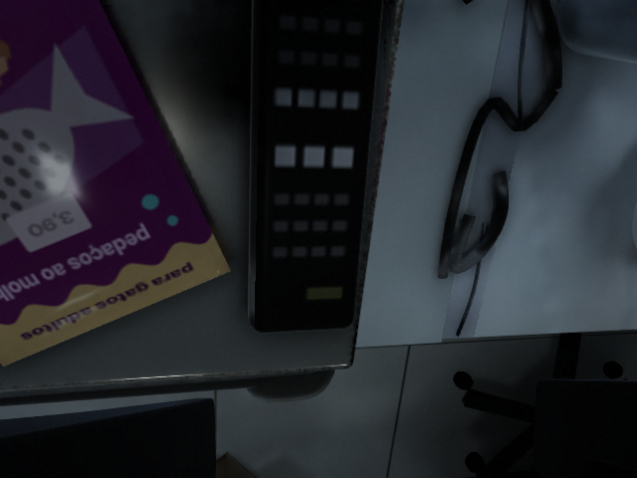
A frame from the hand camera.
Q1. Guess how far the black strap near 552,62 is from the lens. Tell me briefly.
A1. The camera is 323 millimetres from the black strap near 552,62.

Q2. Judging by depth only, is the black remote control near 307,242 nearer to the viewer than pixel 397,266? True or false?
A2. true

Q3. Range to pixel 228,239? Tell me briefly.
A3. Approximately 204 millimetres.

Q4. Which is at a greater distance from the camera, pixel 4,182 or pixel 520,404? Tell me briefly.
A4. Farther: pixel 520,404

